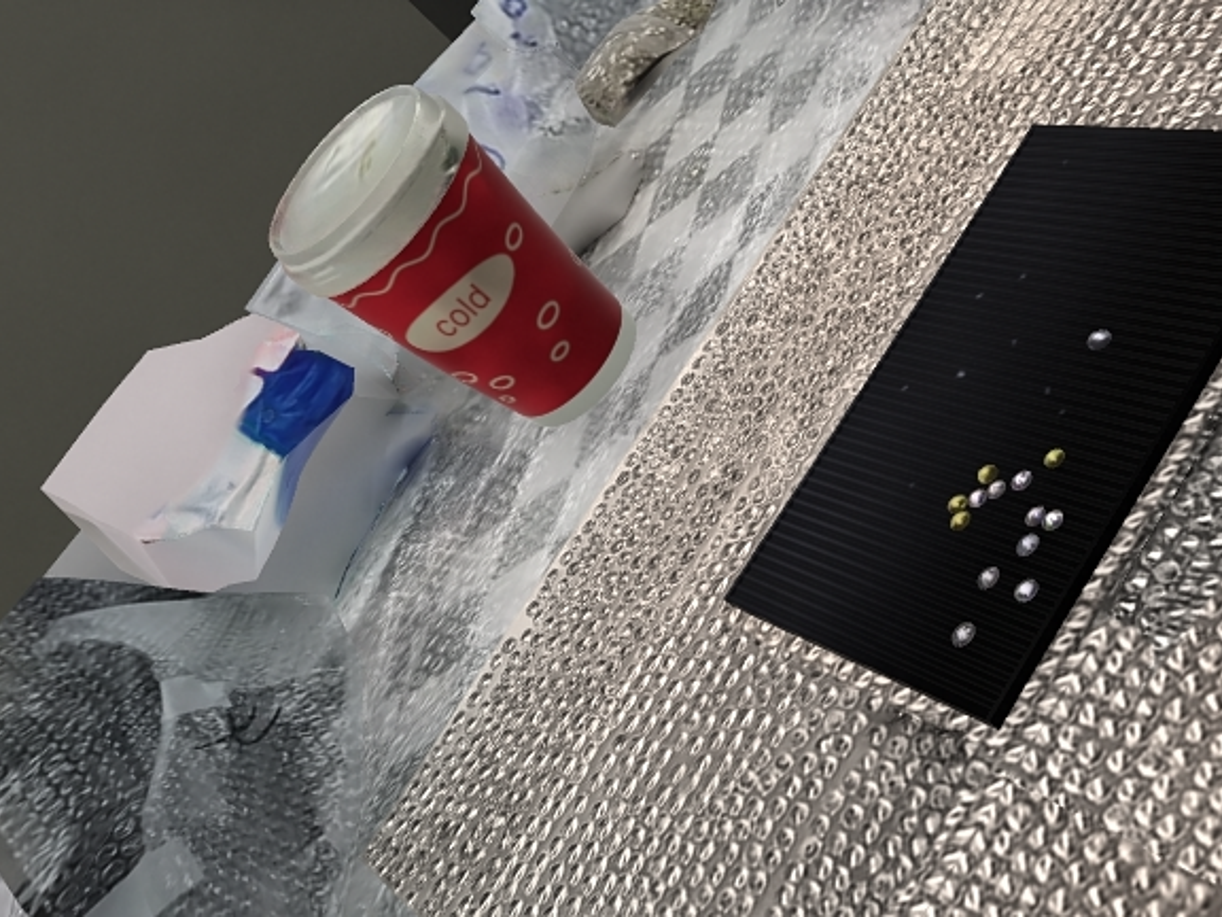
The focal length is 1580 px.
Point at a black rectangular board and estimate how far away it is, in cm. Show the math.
Location: (1015, 393)
Edge pixels: (860, 666), (1182, 129)
Apparent span = sqrt((1182 - 860)^2 + (666 - 129)^2) = 626 px
Actual span: about 17.8 cm
Depth = focal length * actual span / apparent span = 1580 * 17.8 / 626 = 44.9 cm
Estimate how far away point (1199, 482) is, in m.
0.383
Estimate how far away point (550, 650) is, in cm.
51.7
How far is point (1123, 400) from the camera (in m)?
0.404
